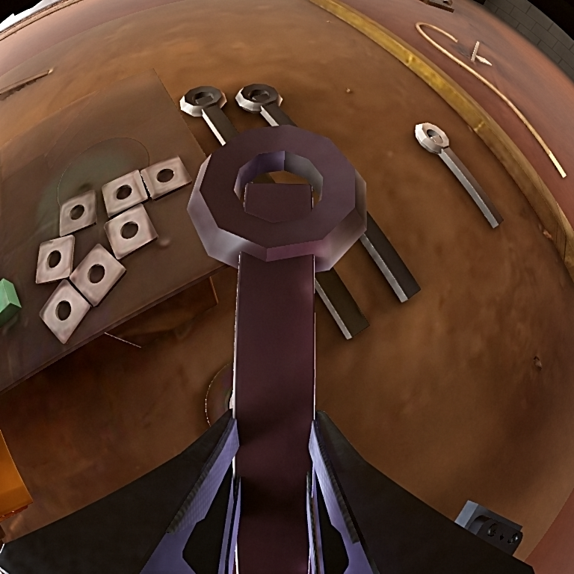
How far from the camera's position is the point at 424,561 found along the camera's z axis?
0.077 ft

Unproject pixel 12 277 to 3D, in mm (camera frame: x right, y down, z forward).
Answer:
(-205, -7, 150)

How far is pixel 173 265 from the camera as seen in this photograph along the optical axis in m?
0.172

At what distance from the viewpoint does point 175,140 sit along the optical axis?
205 millimetres

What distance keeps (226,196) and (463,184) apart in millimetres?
459

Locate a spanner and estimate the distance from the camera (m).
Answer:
(270,222), 0.099 m

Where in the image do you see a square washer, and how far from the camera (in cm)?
(110, 202), 17.6 cm

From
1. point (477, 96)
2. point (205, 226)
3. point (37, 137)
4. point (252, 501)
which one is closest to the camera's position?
point (252, 501)

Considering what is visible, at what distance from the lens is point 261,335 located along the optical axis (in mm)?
89

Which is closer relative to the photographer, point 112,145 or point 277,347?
point 277,347

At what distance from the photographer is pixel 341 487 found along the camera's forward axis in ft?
0.151

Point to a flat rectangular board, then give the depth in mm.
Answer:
(168, 274), 170 mm

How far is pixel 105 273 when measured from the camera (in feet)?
0.527

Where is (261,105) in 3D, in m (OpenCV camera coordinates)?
(-0.038, -0.267, 0.371)

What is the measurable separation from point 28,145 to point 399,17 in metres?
1.245

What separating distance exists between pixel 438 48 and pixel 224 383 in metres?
1.103

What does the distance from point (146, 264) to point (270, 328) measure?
0.119 metres

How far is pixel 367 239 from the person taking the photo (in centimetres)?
32.3

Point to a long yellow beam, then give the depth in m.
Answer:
(544,199), 0.397 m

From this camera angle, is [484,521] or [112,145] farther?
[112,145]

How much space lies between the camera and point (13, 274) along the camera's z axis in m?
0.151
